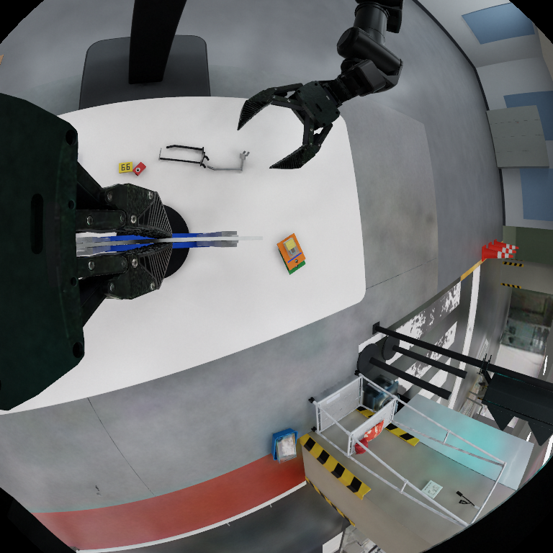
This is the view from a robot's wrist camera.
**Question:** Could you estimate how far the orange blister package @ (286, 248) is from the camera?
**Answer:** Approx. 22.6 inches.

**Question:** Give the depth of pixel (160, 268) relative to the camera.
**Answer:** Approx. 6.2 inches.

**Question:** For the rack @ (357, 434) and the panel @ (234, 237), which is farther from the camera?
**Answer:** The rack.

**Question:** what depth is pixel (162, 438) at
**Answer:** Approx. 49.5 inches.

**Question:** Distance of the blue bin @ (278, 442) from camera < 40 inches?
**Answer:** No.

**Question:** I wonder if pixel (207, 422) is further away from the camera than pixel (312, 156).
**Answer:** Yes.

**Question:** please estimate depth for pixel (289, 163)
**Answer:** Approx. 14.8 inches.

**Question:** From this vantage point, how far off is pixel (272, 427)?
**Answer:** Approx. 66.6 inches.

